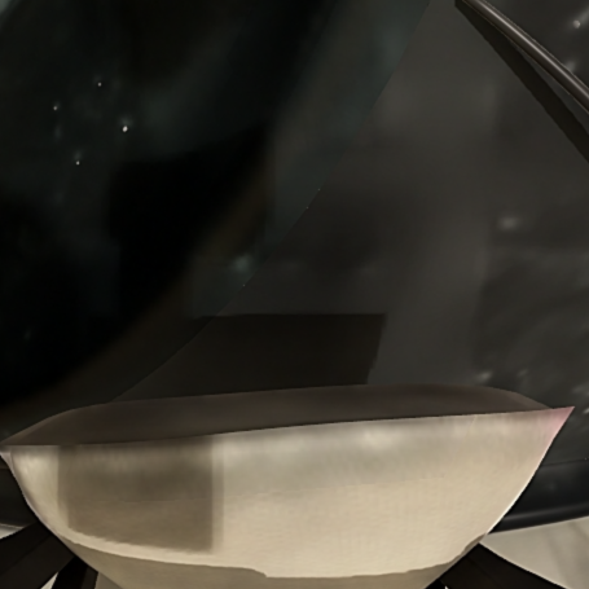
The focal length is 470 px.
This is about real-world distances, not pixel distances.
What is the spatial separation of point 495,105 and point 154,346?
0.348 feet

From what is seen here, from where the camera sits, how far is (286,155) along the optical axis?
0.314 ft

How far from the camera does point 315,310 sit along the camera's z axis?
120 millimetres

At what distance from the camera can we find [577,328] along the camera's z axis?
0.413 ft

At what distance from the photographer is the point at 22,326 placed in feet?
0.618

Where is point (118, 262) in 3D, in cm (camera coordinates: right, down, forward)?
(-6.5, -1.3, 16.6)

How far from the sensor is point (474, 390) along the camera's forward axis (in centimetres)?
6.7

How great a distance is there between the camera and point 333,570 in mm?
61

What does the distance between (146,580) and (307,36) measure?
10.7 cm

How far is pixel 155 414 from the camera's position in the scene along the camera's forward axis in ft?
0.208

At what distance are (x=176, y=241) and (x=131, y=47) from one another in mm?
136

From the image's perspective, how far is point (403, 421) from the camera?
0.183 feet

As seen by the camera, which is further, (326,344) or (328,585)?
(326,344)

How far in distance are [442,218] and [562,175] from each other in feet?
0.103

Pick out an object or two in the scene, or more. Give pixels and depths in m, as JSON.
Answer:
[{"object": "beige sponge", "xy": [317, 505], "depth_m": 0.054}]

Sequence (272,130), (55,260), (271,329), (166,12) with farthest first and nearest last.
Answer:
(55,260)
(166,12)
(271,329)
(272,130)

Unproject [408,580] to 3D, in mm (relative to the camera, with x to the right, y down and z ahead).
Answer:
(21, 48, 68)

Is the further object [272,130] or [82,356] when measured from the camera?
[82,356]
